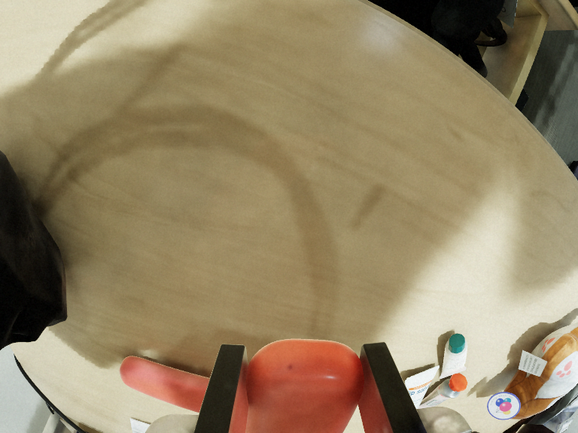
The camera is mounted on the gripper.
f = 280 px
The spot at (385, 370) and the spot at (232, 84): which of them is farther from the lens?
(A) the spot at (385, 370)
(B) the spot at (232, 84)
(B) the spot at (232, 84)

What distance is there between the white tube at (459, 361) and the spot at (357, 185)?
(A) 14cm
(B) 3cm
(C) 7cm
(A) 14cm

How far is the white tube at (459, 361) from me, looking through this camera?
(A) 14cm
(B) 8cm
(A) 14cm

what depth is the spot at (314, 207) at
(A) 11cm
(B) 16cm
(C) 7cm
(A) 11cm

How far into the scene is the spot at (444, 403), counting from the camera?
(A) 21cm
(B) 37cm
(A) 21cm

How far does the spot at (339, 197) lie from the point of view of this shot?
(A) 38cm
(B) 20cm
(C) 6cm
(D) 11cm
(D) 11cm

